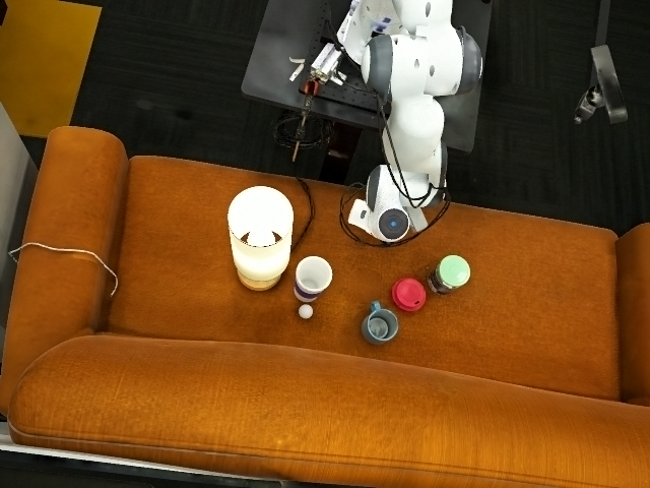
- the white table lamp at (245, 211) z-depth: 155 cm
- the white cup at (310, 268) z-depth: 171 cm
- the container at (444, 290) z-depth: 178 cm
